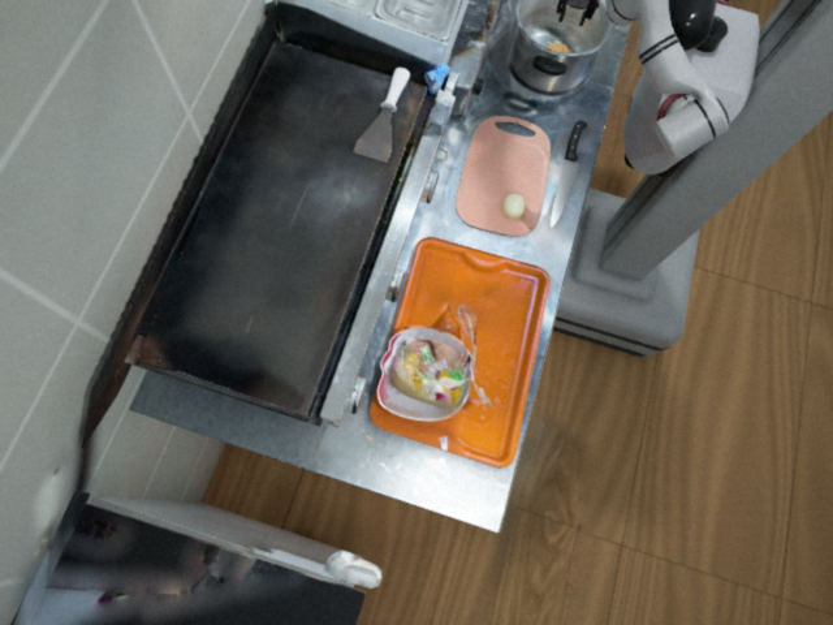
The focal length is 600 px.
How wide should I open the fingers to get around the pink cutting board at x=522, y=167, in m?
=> 0.22 metres or so.
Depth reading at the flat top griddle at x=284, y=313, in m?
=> Its depth is about 1.16 metres.
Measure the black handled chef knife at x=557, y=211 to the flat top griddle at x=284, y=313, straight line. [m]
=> The distance is about 0.76 metres.
